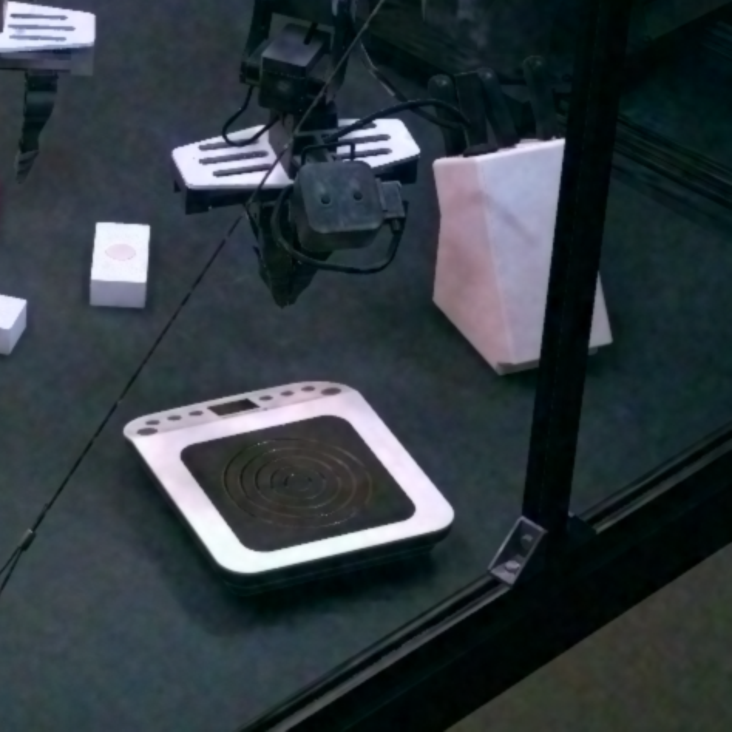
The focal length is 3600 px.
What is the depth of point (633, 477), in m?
2.22
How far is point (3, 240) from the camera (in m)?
2.42
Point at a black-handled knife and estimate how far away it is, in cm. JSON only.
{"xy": [545, 110], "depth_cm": 230.8}
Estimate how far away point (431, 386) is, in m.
2.30
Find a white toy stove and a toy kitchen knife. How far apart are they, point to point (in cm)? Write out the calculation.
White toy stove: pixel (254, 485), depth ~ 214.2 cm
Toy kitchen knife: pixel (491, 85), depth ~ 230.1 cm
Difference across the image ~ 28.7 cm
Depth difference = 230.1 - 214.2 = 15.9 cm
Distance = sqrt(difference across the image**2 + depth difference**2) = sqrt(28.7**2 + 15.9**2) = 32.8 cm
